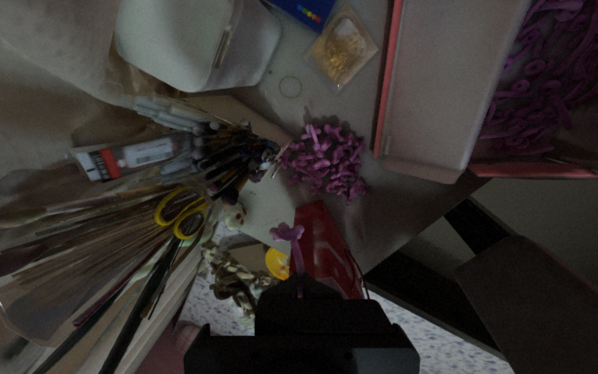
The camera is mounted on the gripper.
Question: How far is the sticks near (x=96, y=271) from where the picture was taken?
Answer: 18.4 cm

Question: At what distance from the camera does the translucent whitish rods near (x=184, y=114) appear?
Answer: 22.5 cm

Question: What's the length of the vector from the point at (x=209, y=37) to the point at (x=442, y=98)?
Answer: 31.9 cm

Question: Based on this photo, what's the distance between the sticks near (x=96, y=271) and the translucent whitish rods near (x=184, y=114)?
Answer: 18.9 cm

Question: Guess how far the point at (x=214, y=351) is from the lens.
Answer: 7.9 cm

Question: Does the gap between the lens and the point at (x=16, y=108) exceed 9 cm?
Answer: yes

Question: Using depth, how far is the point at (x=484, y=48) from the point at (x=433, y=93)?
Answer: 6.5 cm

